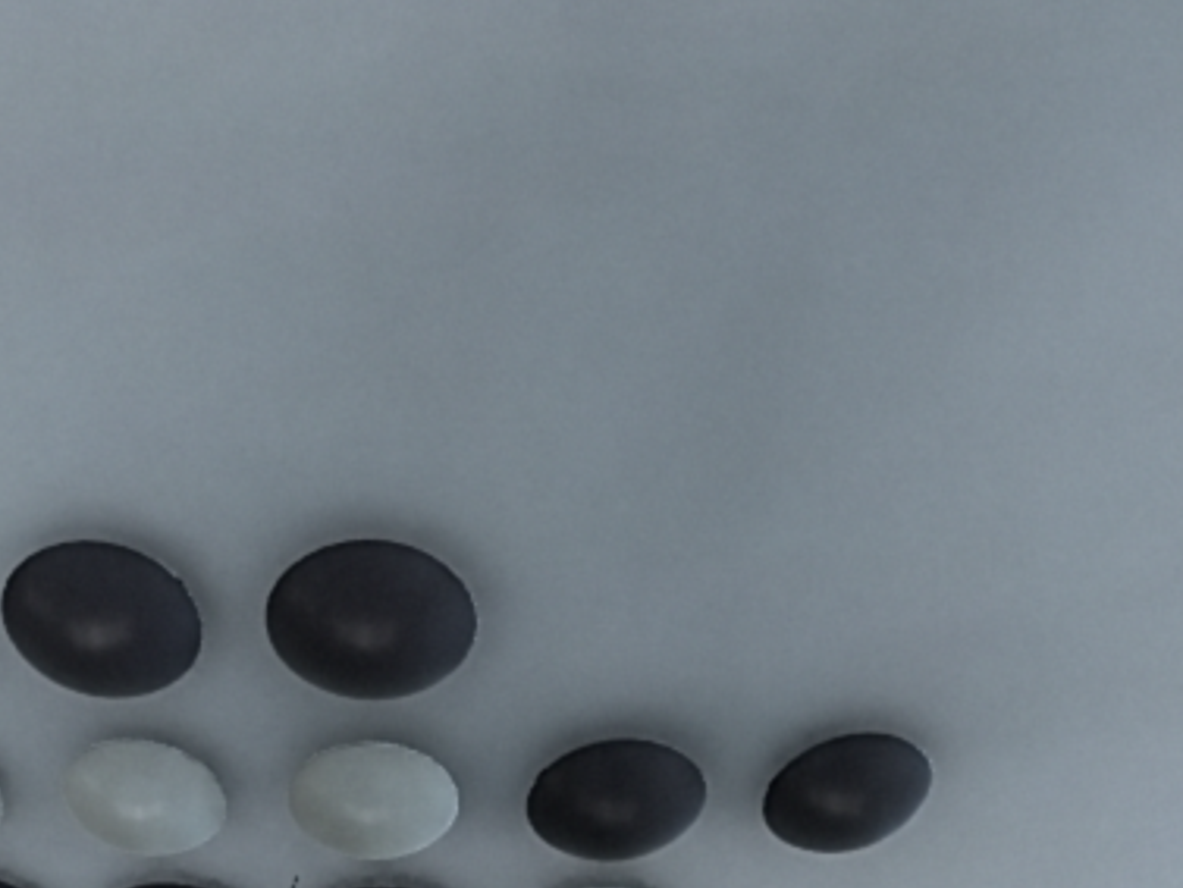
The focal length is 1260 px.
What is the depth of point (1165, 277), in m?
0.088
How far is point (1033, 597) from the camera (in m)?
0.110
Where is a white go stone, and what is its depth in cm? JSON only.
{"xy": [343, 817], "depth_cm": 12.0}
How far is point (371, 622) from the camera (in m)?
0.104
